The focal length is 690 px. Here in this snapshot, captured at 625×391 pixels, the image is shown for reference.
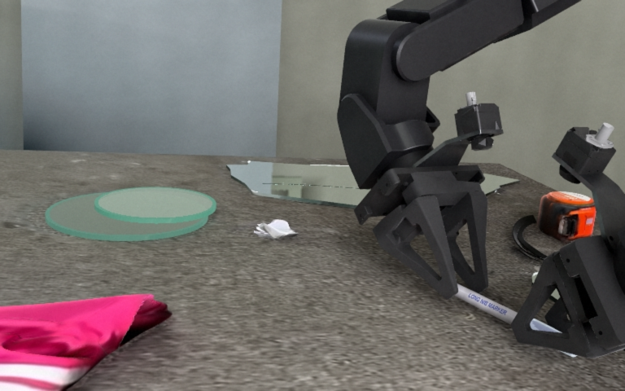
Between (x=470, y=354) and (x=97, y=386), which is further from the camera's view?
(x=470, y=354)

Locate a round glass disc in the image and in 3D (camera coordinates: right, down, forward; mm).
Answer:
(178, 207), at (-144, 13, 741)

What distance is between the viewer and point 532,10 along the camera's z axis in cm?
63.4

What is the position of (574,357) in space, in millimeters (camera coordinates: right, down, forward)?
(183, 113, 484)

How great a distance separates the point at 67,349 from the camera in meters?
0.402

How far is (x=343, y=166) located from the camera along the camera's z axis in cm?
103.3

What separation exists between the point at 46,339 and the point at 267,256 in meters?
0.263

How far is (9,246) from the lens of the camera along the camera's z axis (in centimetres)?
61.8

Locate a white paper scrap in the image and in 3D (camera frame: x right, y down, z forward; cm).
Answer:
(277, 230), at (-3.6, 3.6, 69.3)

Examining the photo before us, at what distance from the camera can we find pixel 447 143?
1.780 feet

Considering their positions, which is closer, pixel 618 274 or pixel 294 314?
pixel 618 274

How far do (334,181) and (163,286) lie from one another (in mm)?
420

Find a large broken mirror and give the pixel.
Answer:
(278,185)

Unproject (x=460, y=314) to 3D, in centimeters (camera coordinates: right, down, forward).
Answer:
(11.6, 9.3, 54.1)

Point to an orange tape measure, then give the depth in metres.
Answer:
(566, 224), 0.727 metres

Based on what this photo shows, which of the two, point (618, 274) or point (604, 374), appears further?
point (604, 374)

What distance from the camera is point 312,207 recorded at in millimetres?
815

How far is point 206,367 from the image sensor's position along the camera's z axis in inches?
17.07

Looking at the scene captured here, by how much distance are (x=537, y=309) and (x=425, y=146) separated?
0.561 feet

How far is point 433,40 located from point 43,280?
377mm

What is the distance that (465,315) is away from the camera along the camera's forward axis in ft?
1.772
